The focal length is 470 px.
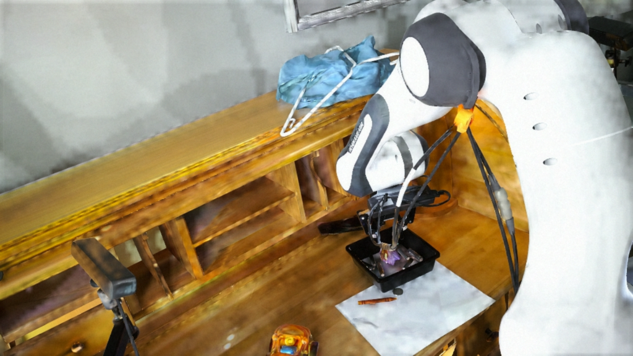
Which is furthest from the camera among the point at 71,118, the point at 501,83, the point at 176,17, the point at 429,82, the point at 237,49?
the point at 237,49

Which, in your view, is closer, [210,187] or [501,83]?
[501,83]

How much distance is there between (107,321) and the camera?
866 millimetres

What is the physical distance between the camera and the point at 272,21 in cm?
120.2

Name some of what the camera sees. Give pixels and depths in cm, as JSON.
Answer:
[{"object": "white paper sheet", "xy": [413, 324], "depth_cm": 100.9}, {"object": "white hanger", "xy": [332, 91], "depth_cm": 99.9}]

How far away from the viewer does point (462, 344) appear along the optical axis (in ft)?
3.46

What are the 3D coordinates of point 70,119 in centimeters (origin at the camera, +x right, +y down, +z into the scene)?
(-51.2, -12.2, 98.9)

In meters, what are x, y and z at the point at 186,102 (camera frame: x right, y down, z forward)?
(-0.308, -0.179, 1.130)

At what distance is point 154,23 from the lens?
103.3 cm

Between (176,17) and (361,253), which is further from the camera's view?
(361,253)

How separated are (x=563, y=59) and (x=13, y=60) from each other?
0.93 meters

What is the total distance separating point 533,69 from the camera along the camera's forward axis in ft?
1.46

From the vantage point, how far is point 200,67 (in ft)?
3.69

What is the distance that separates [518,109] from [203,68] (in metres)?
0.84

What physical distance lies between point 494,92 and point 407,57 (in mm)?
103

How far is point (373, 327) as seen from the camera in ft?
3.33

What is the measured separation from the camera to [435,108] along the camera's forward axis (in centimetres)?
70.2

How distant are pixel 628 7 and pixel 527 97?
5.394 feet
